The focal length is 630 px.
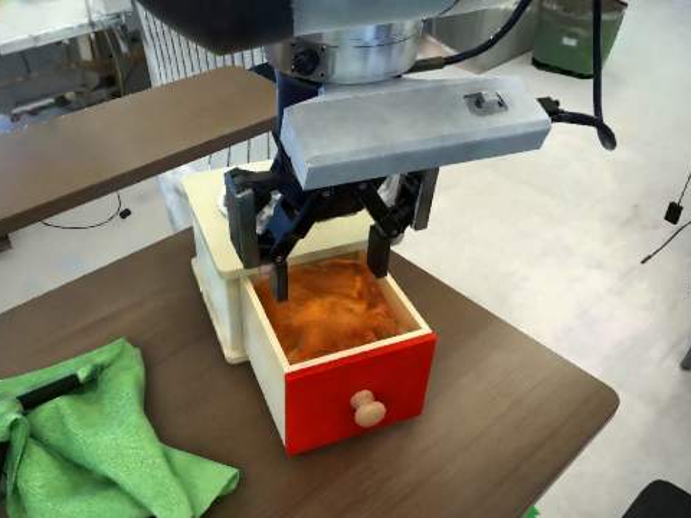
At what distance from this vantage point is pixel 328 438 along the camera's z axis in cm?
47.4

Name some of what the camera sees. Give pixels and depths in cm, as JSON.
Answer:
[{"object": "green cloth", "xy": [29, 446], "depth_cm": 43.8}, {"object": "wooden drawer box", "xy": [370, 374], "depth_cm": 44.6}]

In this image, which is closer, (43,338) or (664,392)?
(43,338)

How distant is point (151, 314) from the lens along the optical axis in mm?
590

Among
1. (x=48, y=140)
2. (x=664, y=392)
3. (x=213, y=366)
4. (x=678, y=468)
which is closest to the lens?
(x=213, y=366)

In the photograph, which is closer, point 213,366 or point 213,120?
point 213,366

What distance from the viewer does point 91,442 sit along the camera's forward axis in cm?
43.8

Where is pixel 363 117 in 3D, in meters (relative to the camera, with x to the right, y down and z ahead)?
(0.008, -0.067, 0.295)

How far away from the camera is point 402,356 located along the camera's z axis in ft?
1.470

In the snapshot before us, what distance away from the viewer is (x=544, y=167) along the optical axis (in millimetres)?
2297

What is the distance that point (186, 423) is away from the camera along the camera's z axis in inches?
19.54

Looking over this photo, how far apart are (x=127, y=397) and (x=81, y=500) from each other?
86 mm

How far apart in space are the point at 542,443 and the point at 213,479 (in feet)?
0.841

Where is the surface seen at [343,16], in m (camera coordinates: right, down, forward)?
(-0.001, -0.084, 0.216)

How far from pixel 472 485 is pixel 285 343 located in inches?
6.88

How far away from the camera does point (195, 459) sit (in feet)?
1.498

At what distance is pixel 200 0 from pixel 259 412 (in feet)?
1.258

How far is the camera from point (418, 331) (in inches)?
17.94
